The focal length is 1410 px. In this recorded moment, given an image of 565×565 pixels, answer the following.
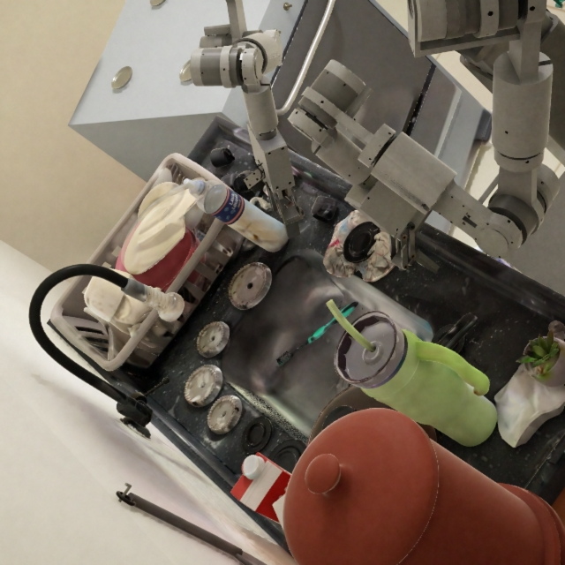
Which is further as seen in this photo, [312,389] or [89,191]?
[89,191]

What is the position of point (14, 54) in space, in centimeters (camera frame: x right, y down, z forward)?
(-72.1, -61.4, 378.4)

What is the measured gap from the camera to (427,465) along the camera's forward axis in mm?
1434

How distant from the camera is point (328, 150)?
1.931 metres

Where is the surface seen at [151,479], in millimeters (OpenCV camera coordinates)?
(-182, 273, 1946)

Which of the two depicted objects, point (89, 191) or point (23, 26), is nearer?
point (23, 26)

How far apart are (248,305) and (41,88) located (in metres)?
1.553

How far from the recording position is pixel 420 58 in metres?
3.418

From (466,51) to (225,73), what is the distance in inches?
14.81

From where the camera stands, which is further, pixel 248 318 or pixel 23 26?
pixel 23 26

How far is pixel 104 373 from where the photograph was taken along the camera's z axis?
263.2 centimetres

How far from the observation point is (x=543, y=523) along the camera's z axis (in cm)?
159.4

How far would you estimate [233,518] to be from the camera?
2.093m

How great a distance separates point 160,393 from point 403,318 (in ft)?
1.600

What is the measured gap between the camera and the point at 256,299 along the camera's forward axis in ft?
8.338

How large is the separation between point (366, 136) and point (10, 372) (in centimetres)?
61.2

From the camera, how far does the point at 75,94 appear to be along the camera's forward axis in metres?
3.921
